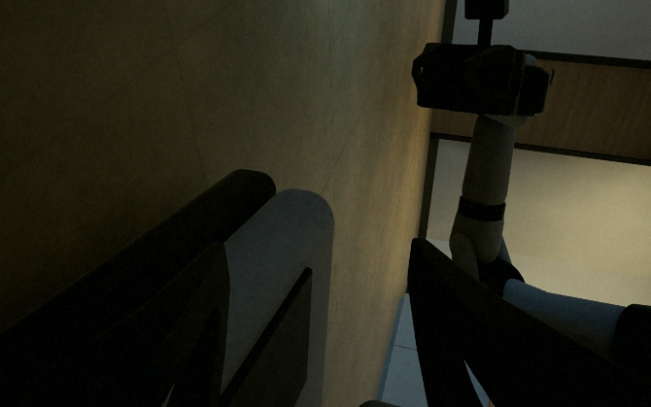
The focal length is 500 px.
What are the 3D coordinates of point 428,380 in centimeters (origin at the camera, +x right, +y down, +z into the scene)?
(2.2, 3.8, 10.7)

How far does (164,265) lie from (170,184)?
0.622 feet

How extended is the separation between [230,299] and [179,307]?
0.32 metres

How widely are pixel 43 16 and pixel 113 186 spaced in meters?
0.17

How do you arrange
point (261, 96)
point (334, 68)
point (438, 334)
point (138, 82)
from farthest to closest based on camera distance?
1. point (334, 68)
2. point (261, 96)
3. point (138, 82)
4. point (438, 334)

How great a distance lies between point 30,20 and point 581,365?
42.8 cm

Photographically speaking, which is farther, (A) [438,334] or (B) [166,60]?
(B) [166,60]

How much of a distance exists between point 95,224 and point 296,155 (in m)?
0.59

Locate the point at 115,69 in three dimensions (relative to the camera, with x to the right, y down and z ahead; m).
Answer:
(-0.199, -0.127, 0.468)

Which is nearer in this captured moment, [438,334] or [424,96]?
[438,334]

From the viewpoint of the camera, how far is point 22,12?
0.36 metres

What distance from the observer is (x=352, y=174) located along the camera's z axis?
1631mm

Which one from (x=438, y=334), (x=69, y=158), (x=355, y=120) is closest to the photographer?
(x=438, y=334)

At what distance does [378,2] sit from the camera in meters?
1.58

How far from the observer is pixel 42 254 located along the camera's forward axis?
0.42 metres

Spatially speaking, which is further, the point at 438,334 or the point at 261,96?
the point at 261,96

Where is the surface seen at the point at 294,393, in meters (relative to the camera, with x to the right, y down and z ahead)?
(-0.032, 0.199, 0.526)

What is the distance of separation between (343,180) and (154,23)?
1.04 m

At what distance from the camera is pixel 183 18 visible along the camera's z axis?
1.839 feet

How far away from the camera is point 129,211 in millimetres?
527

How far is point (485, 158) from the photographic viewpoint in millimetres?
665

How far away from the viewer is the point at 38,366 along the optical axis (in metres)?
0.31

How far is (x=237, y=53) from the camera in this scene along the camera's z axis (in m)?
0.70
